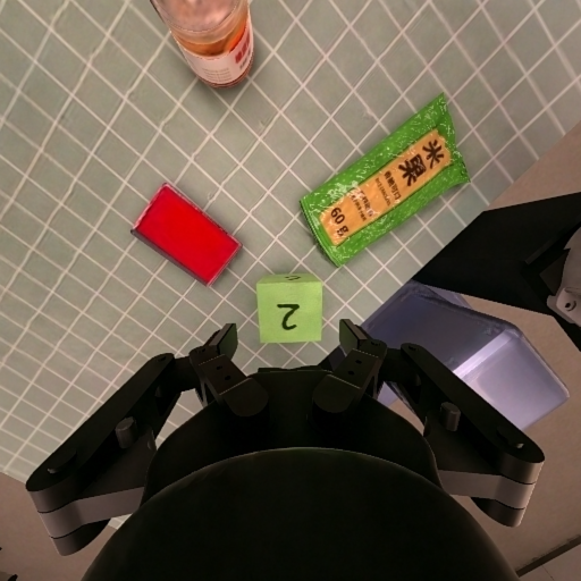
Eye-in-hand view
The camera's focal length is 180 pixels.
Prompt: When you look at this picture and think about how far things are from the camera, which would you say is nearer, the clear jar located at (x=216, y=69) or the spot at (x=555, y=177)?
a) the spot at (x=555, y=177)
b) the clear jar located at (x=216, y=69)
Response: b

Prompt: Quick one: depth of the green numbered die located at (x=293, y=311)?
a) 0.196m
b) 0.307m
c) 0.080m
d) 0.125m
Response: a

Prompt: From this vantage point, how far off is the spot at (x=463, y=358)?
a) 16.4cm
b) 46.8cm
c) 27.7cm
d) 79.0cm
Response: c

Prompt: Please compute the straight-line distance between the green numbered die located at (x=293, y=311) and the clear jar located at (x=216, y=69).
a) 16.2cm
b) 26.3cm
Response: b

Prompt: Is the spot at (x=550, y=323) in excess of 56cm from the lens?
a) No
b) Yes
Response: b

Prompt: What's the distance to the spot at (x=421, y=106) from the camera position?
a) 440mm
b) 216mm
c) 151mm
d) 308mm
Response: b

